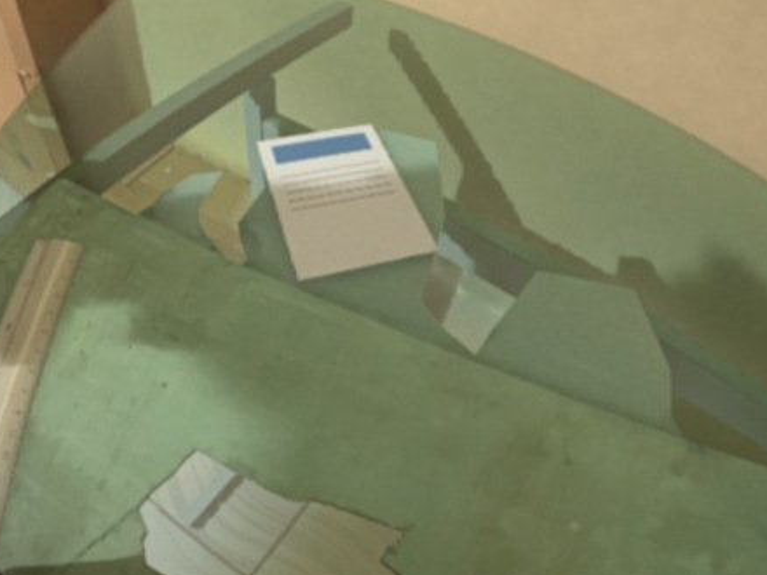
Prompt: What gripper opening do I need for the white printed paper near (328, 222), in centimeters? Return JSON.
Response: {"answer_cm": 7.0}

